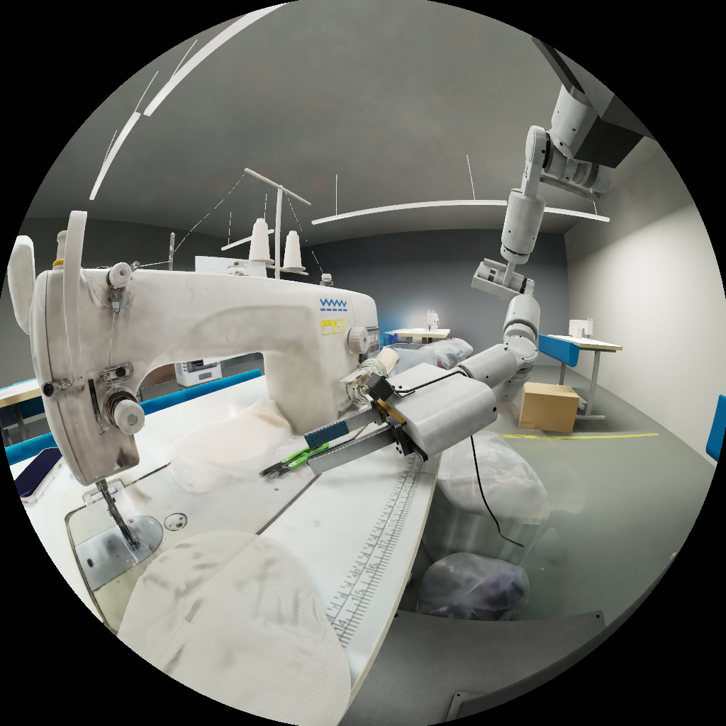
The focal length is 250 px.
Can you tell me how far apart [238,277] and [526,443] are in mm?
2110

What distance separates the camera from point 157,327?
14.0cm

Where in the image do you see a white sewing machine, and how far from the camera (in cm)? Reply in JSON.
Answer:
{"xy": [106, 321], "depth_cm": 10.1}

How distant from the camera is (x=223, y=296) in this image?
19.3 cm

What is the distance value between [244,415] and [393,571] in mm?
315

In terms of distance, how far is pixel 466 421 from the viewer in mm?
221

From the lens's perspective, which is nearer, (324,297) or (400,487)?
(400,487)

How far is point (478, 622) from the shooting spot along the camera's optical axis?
31.5cm

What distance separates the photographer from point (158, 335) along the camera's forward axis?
0.464 ft

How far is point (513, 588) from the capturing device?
48.5 centimetres

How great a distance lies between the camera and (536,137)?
216 millimetres

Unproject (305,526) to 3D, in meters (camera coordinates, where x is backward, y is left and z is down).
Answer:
(-0.181, 0.049, 0.139)

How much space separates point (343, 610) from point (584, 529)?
1.387m

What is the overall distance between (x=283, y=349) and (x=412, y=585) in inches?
37.85

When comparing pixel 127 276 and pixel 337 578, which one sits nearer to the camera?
pixel 127 276

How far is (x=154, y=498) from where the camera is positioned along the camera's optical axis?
0.579 ft

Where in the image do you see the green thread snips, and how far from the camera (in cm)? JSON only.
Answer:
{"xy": [303, 460], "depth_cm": 27.9}

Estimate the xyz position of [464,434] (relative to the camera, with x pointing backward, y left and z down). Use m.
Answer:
(-0.223, -0.097, 0.068)
